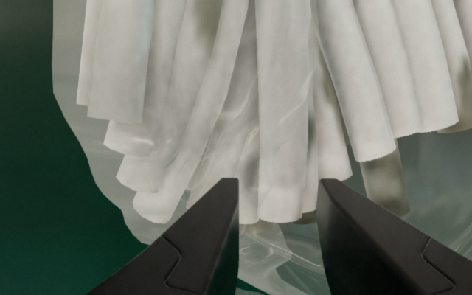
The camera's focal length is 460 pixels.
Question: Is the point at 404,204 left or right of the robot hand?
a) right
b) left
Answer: a)

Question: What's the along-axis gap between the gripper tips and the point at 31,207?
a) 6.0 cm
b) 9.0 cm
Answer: a)

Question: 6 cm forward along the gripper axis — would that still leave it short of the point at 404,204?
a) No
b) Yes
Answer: a)

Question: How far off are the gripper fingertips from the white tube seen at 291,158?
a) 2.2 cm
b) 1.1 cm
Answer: b)

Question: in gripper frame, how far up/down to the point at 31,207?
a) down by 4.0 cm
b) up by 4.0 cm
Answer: a)

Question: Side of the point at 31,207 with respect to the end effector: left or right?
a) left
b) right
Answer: a)

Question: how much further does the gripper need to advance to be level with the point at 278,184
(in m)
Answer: 0.007 m

